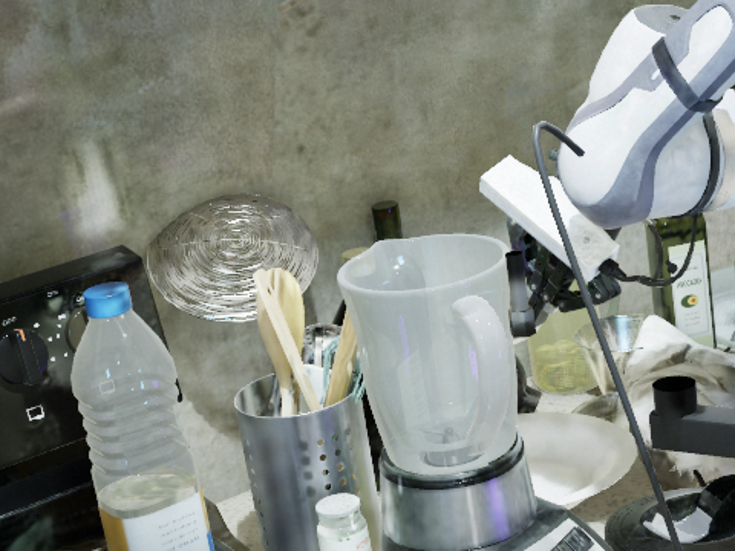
Q: Depth of pixel (71,432) from the viewer in m?
A: 1.6 m from the camera.
Q: Which object lies further away from the lens, pixel (368,57) or the blender jar located at (418,349)?
A: Pixel (368,57) is the farther one.
Q: At what distance from the camera does the round rippled disc located at (152,257) appear in m?
A: The depth is 1.7 m.
Q: Under 2.5 m from the camera, the clear bottle located at (166,518)?
A: yes
Q: ok so pixel (5,97) and pixel (449,130), which one is further away from the camera in this shot
A: Looks like pixel (449,130).
Q: Camera distance of pixel (135,221) in m?
A: It's roughly 1.7 m from the lens.
Q: If I'm looking through this camera, how far away is pixel (221,103) in m?
A: Roughly 1.8 m from the viewpoint.
Q: For this image, determine the depth of pixel (71,198). (Unit: m)
A: Its depth is about 1.7 m.
